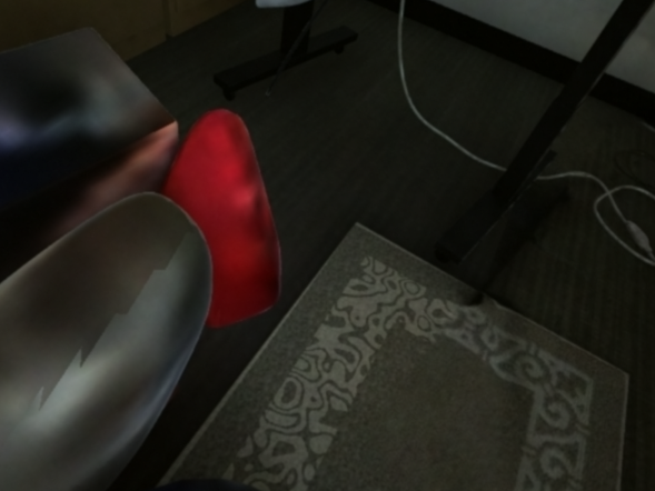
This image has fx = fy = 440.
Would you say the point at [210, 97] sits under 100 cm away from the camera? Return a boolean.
false

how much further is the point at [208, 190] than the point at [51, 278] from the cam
12.5 cm more distance.

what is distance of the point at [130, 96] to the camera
Somewhere near 31.7 cm.

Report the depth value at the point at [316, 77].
Roughly 150.5 cm.

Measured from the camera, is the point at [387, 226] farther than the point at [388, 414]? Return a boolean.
true

